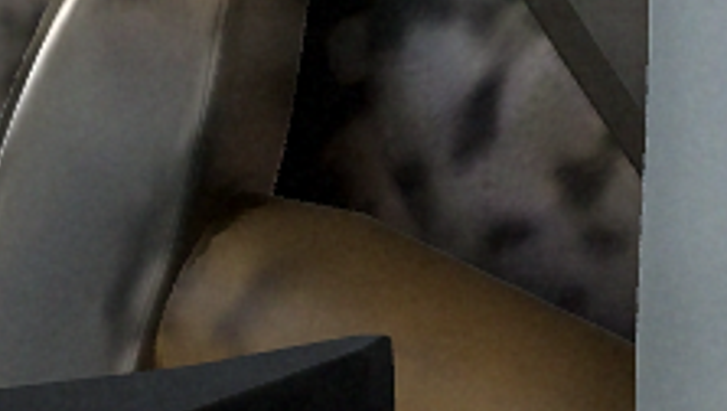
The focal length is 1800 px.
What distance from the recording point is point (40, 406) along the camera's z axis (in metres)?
0.065

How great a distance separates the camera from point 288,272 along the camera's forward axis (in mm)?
156

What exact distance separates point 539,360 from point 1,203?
0.164 feet

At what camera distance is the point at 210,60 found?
15.4 centimetres

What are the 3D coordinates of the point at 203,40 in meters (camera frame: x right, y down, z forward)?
(-0.013, -0.014, 0.154)

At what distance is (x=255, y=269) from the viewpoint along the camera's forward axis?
0.157 m

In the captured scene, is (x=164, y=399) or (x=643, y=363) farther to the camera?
(x=643, y=363)

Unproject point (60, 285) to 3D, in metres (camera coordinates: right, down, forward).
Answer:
(-0.027, 0.007, 0.162)

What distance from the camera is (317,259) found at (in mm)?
156

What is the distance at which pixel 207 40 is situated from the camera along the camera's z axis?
154 mm

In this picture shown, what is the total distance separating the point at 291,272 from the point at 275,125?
0.018 meters

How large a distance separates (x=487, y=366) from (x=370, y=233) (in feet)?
0.056

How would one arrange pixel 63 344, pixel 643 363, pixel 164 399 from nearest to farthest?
pixel 164 399, pixel 643 363, pixel 63 344

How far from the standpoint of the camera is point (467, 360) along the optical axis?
5.93 inches

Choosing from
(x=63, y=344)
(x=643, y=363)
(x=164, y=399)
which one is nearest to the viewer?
(x=164, y=399)

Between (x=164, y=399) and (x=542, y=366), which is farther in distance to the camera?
(x=542, y=366)

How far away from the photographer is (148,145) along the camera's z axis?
0.157m

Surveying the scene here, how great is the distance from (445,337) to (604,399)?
0.047 feet

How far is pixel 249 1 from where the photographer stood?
155 millimetres

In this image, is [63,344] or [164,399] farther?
[63,344]

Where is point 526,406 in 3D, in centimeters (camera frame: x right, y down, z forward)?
(1.3, 1.7, 14.8)
